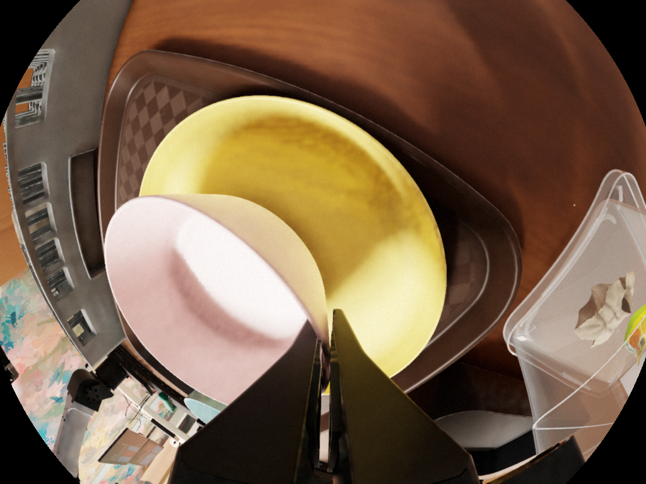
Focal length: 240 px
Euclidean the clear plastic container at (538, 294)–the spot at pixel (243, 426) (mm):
147
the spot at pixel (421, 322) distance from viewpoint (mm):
109
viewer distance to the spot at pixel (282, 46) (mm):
86
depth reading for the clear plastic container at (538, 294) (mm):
91
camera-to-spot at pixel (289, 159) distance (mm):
103
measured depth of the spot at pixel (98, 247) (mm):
199
